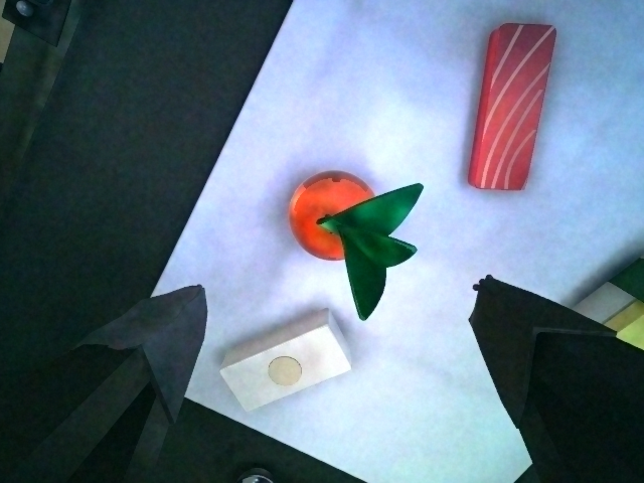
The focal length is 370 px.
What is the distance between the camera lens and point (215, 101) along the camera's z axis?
7.76 inches

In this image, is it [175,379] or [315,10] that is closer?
[175,379]

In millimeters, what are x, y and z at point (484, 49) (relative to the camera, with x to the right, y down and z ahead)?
(79, -93, 182)

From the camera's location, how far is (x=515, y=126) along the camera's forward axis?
0.180 metres

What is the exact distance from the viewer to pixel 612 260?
8.32 inches

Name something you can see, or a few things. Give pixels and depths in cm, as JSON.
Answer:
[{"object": "toy salmon slice", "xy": [517, 49], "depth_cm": 17.1}, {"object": "orange toy leafy produce", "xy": [357, 236], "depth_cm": 13.2}]

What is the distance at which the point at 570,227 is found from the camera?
0.677 feet

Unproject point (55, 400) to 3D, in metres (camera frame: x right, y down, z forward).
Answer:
(-0.038, 0.023, 0.054)

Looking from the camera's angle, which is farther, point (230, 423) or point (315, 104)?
point (230, 423)

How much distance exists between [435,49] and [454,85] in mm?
19

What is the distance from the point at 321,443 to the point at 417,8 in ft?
0.856

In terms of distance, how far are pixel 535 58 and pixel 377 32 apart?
0.074 metres

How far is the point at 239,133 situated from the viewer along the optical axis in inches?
7.65

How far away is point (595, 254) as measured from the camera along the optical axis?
211mm

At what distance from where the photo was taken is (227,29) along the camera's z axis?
18.7 cm

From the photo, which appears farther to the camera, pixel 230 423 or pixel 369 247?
pixel 230 423

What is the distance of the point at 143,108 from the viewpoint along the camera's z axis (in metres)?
0.199

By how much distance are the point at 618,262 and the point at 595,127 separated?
0.257ft
